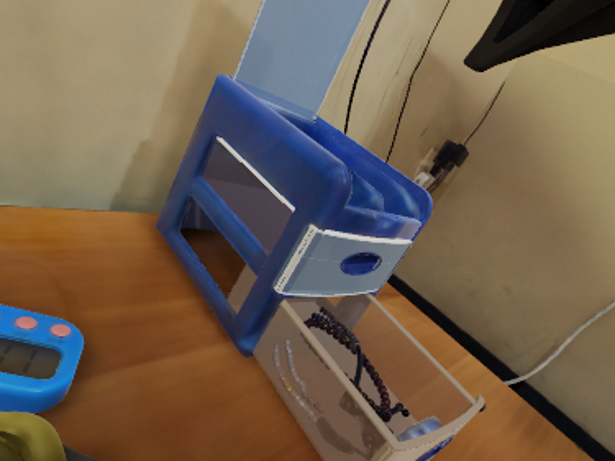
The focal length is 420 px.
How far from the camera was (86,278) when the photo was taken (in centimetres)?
30.2

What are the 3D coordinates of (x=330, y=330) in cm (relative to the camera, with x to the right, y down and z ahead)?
(1.9, 9.4, 38.6)

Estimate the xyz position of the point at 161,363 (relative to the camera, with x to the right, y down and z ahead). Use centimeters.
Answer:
(-9.8, 8.9, 26.9)

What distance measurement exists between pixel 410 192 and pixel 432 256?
778mm

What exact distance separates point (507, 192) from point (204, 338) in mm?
891

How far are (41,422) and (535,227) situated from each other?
3.373 feet

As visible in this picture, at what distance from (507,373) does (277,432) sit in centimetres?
89.0

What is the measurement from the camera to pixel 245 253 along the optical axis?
32.1 centimetres

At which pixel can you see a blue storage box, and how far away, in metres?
(307,214), 0.282 metres

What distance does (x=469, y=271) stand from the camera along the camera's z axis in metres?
1.049

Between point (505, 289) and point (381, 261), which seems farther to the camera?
point (505, 289)

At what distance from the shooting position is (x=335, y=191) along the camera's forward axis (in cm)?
26.9

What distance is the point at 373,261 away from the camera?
0.347 metres

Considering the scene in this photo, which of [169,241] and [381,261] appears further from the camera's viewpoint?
[169,241]

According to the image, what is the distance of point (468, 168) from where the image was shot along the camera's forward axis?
1055mm

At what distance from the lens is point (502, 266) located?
1.008 meters

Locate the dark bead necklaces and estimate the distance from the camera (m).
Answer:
(337,332), 0.387 m

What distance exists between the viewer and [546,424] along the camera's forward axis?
471 mm

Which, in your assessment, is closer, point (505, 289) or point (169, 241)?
point (169, 241)
